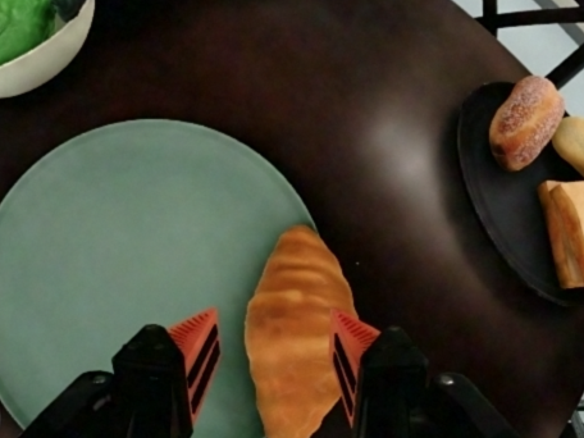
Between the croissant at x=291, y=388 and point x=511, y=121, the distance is 30.3cm.
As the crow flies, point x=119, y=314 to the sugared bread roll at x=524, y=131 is 37.5cm.
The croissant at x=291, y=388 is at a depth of 20.8cm.
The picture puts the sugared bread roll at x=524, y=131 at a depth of 31.8cm.
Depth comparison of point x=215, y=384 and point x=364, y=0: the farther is point x=364, y=0.
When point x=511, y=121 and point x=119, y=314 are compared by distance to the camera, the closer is point x=119, y=314.
